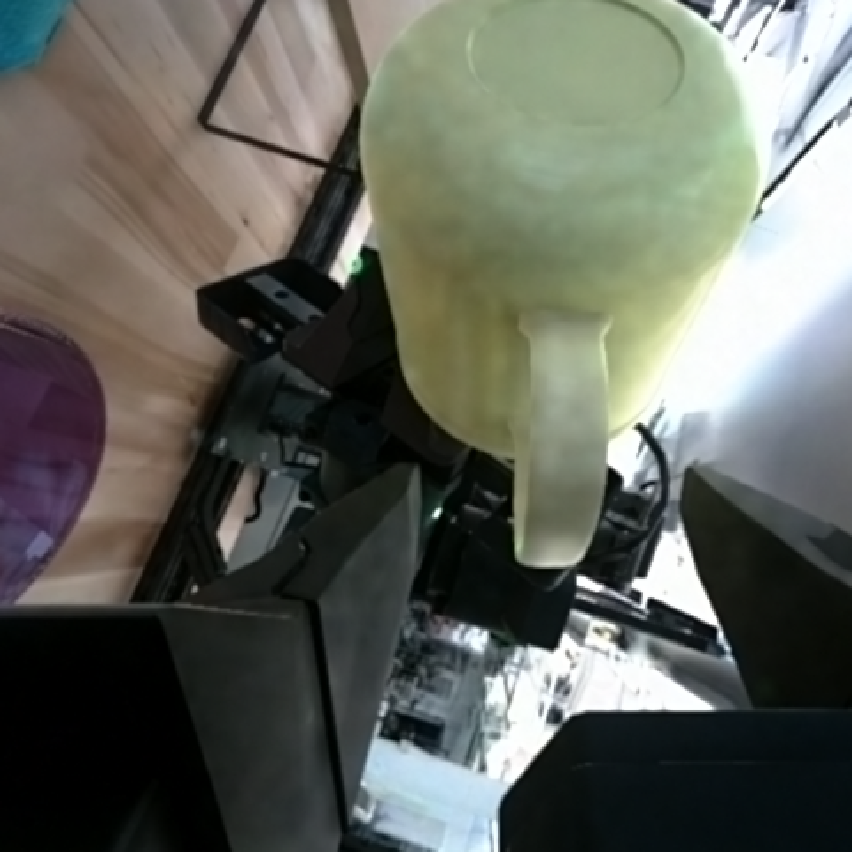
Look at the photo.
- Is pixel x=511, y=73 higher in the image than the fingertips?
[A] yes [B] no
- [A] yes
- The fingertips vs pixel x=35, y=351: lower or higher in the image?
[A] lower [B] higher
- [A] lower
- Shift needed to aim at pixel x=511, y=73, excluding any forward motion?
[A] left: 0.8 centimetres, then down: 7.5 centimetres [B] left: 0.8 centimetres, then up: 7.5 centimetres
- [B] left: 0.8 centimetres, then up: 7.5 centimetres
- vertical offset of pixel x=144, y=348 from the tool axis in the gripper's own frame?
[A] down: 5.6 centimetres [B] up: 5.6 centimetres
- [A] down: 5.6 centimetres
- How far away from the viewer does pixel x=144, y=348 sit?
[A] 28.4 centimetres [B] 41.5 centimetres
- [B] 41.5 centimetres
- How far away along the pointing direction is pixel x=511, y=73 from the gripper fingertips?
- 1.2 centimetres
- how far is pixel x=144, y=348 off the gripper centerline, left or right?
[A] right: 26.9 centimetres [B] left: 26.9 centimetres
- [B] left: 26.9 centimetres
